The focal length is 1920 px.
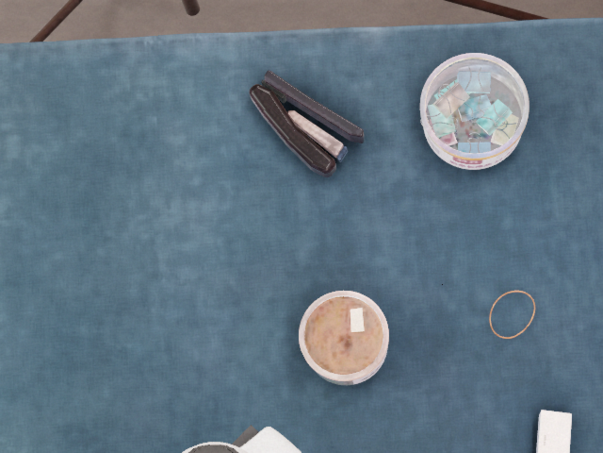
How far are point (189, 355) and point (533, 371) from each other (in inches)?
12.93

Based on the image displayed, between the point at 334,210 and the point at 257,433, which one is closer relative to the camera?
the point at 257,433

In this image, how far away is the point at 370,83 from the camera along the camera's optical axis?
1.882 m

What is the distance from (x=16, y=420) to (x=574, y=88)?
0.628 meters

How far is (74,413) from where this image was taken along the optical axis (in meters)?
1.835

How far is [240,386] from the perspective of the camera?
72.06 inches

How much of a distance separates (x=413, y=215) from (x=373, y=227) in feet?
0.131

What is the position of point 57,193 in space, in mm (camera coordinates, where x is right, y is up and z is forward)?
(-239, 32, 1880)

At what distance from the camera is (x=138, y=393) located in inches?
72.26

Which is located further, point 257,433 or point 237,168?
point 237,168

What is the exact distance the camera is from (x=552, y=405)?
1808mm

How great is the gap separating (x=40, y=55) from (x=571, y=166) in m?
0.537

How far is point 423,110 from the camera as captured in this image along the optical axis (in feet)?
5.945

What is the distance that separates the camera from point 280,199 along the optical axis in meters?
1.864

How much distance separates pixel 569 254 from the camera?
72.26 inches

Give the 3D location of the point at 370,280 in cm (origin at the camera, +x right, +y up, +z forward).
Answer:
(6.7, -5.2, 184.3)

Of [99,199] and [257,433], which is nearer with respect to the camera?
[257,433]
